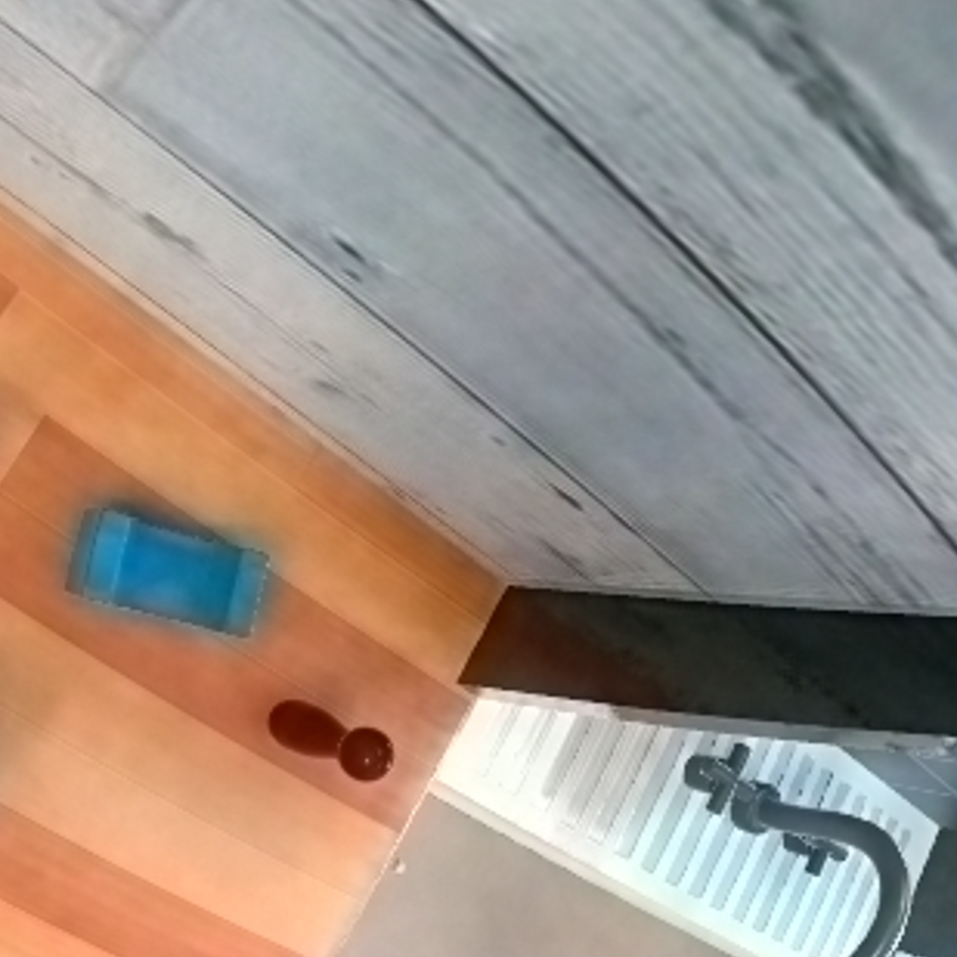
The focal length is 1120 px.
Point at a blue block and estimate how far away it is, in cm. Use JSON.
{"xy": [137, 549], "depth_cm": 35.9}
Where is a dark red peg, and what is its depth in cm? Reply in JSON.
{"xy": [370, 760], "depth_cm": 33.5}
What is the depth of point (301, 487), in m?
0.407
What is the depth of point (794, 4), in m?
0.137
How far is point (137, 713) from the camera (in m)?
0.371
